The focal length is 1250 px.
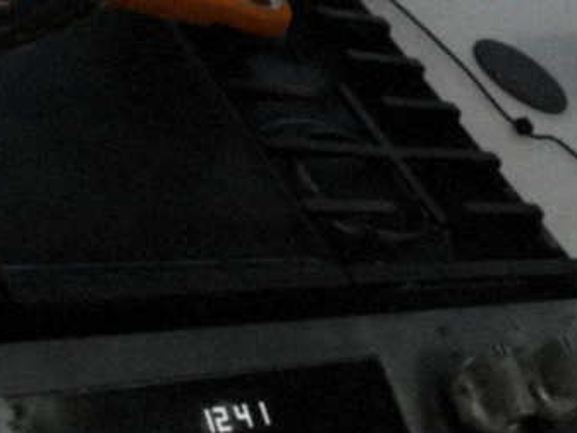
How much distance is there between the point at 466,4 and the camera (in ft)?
4.32

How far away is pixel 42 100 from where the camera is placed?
747 mm

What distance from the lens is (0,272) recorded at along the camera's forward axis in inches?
24.40

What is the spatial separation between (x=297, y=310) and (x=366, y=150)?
185 mm

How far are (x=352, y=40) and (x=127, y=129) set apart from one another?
1.245 feet

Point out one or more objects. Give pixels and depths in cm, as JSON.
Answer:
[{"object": "black stove grate", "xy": [567, 274], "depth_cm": 91.1}, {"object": "range knob", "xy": [562, 382], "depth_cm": 80.6}, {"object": "dark grey disc", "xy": [543, 97], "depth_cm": 120.9}]

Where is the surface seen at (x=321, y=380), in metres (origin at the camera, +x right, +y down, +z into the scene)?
(0.019, 0.093, 0.718)

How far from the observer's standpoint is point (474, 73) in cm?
118.3

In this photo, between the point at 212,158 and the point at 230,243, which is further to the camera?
the point at 212,158

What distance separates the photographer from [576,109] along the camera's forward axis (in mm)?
1248

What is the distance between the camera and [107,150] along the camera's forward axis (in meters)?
0.74

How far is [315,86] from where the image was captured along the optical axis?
3.412 feet

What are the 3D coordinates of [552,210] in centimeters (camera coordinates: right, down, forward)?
(22.3, -0.5, 104.0)

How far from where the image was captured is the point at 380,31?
1.09m

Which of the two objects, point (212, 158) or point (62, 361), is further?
point (212, 158)

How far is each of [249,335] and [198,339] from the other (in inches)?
1.40

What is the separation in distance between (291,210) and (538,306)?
8.34 inches
